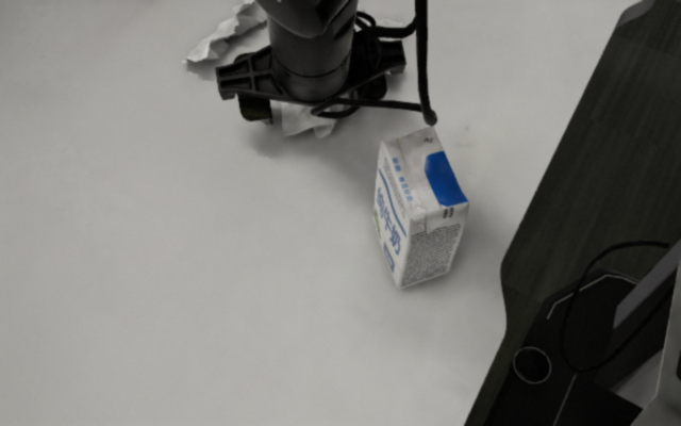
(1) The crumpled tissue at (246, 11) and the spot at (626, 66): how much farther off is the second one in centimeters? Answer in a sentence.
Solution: Depth difference is 97.1 centimeters.
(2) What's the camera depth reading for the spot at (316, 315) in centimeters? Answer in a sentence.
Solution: That's 46.7 centimeters.
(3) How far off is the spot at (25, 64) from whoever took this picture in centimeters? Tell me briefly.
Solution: Approximately 60.6 centimeters.
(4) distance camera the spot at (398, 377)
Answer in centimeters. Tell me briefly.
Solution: Approximately 44.1 centimeters.
